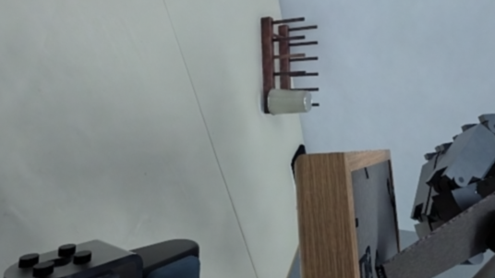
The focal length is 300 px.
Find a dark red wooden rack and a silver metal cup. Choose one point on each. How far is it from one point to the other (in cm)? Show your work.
Dark red wooden rack: pixel (267, 80), depth ≈ 67.6 cm
Silver metal cup: pixel (283, 102), depth ≈ 63.7 cm
Gap in the image plane ≈ 6.1 cm
Depth gap = 67.6 - 63.7 = 3.9 cm
Distance = √(gap in the image plane² + depth gap²) = √(6.1² + 3.9²) = 7.2 cm
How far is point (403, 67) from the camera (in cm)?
75.2
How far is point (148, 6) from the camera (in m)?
0.383
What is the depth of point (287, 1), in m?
0.773
